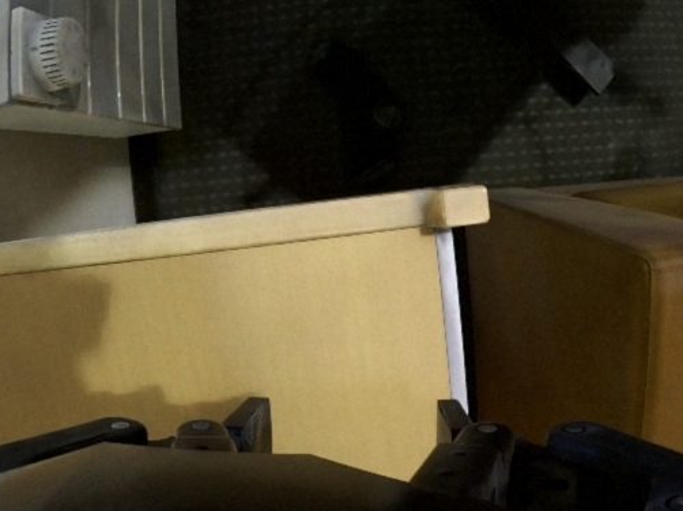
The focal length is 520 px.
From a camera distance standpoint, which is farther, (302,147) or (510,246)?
(302,147)

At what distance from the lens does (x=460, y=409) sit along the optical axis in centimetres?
13.6

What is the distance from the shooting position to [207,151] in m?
0.957

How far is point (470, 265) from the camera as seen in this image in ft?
2.837

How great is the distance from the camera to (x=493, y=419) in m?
0.800

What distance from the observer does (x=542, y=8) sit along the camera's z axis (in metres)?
0.811

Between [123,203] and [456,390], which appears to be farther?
[123,203]

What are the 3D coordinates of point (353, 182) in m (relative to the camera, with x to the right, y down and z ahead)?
(0.021, -0.135, 0.955)

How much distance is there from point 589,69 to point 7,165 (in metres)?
0.937

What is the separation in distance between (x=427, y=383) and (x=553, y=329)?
228mm

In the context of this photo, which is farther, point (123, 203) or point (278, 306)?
point (123, 203)

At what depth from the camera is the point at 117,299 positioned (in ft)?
0.921

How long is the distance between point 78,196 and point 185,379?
508 mm

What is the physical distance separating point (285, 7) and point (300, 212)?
78.1 cm

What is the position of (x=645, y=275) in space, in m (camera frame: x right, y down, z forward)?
(0.184, 0.015, 0.276)

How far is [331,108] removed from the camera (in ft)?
3.058

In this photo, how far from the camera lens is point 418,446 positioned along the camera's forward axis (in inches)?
11.38
